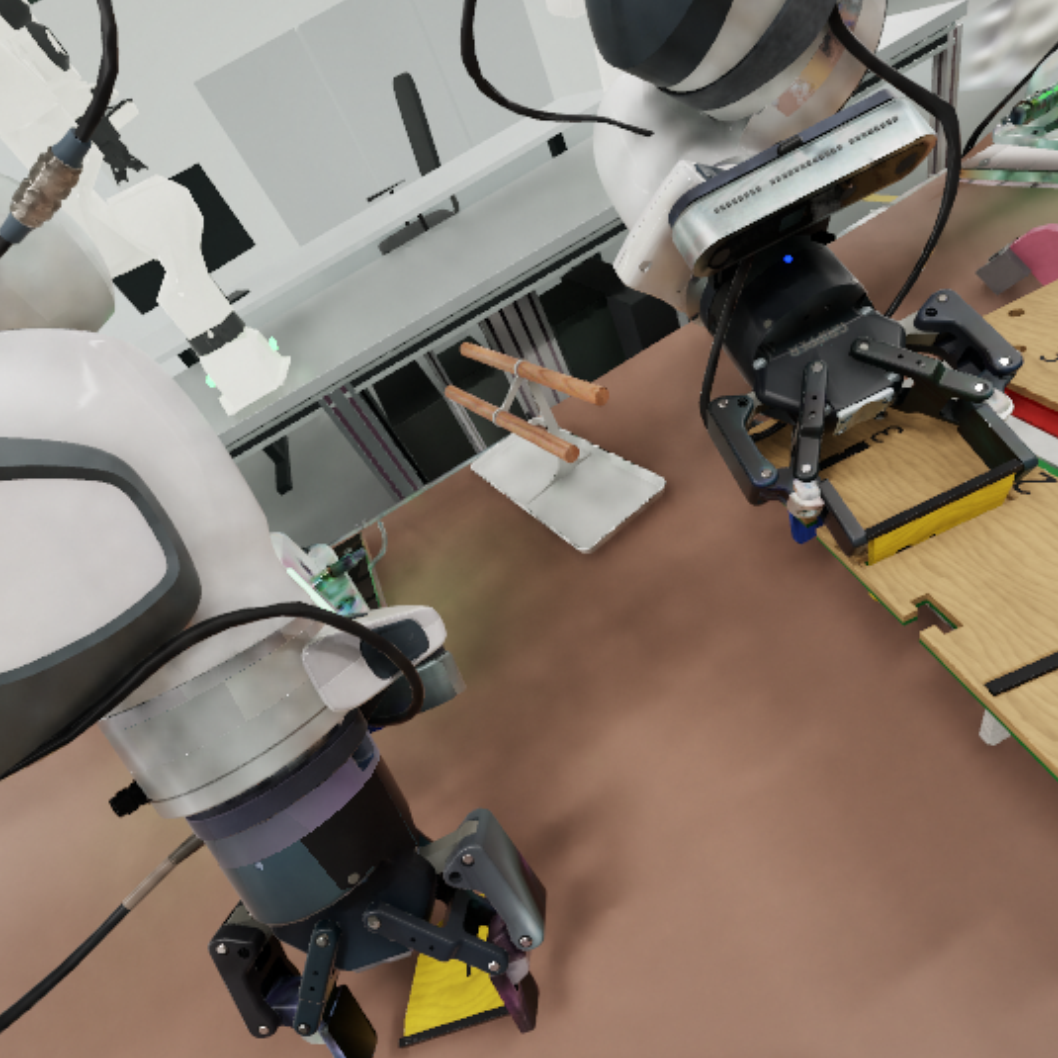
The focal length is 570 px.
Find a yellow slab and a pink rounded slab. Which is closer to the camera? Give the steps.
Yellow slab: at (928, 515), depth ≈ 26.9 cm
Pink rounded slab: at (1031, 256), depth ≈ 50.3 cm
Comparison: 26.9 < 50.3
Closer: yellow slab
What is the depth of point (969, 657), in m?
0.235
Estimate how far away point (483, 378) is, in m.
1.460
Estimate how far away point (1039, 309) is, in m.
0.358
